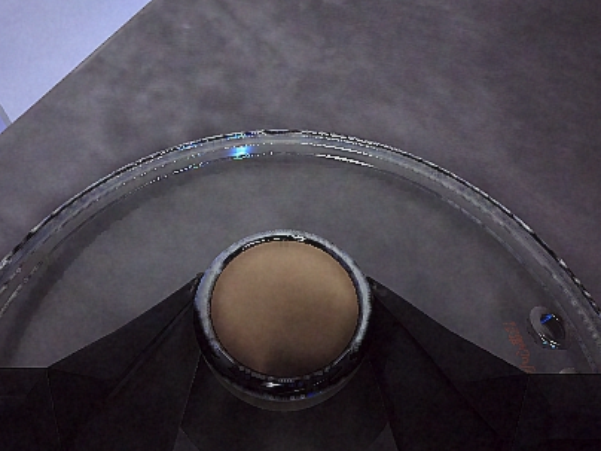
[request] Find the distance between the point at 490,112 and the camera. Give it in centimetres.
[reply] Around 27.7 centimetres
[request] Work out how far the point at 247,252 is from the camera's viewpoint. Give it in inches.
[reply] Around 4.8 inches
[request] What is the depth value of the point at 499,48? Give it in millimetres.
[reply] Around 318 millimetres
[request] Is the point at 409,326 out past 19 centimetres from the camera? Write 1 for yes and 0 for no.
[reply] 0
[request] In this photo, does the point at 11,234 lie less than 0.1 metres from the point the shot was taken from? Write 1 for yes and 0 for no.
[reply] 0
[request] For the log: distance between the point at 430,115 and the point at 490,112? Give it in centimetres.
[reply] Around 3.7 centimetres
